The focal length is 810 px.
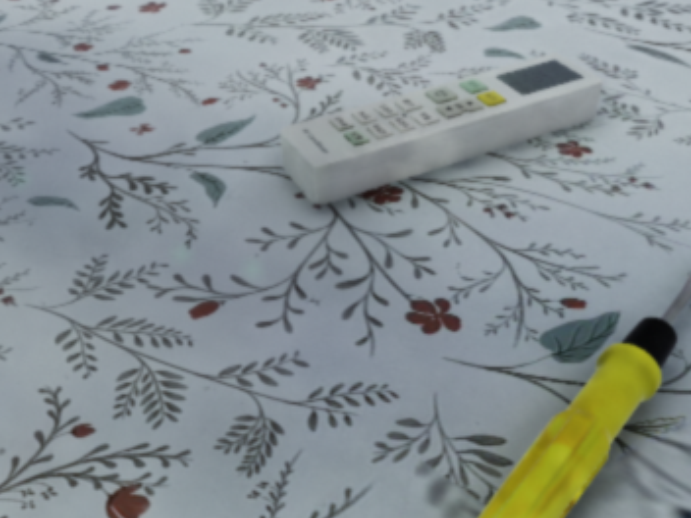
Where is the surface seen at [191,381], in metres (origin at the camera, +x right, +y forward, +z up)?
(-0.049, 0.259, -0.039)

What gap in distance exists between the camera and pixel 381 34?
45.9 centimetres

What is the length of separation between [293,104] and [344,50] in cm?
6.5

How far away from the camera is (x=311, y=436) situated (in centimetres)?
24.0

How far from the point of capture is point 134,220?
12.92 inches

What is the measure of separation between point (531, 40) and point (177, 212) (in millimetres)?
229

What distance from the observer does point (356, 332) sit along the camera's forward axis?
0.898 ft

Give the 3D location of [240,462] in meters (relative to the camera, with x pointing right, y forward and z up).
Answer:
(-0.030, 0.234, -0.059)

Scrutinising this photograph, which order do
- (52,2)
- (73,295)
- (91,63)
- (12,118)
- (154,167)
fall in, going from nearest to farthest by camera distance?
(73,295), (154,167), (12,118), (91,63), (52,2)

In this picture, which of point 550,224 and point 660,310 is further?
point 550,224

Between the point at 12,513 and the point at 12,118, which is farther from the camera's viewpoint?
the point at 12,118

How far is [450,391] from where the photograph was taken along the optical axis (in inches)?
9.91

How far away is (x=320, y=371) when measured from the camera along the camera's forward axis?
0.854 ft

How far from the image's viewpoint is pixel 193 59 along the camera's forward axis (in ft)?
1.45

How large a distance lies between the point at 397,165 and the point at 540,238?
6.6 cm

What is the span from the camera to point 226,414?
248mm

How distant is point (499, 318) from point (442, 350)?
0.083 feet
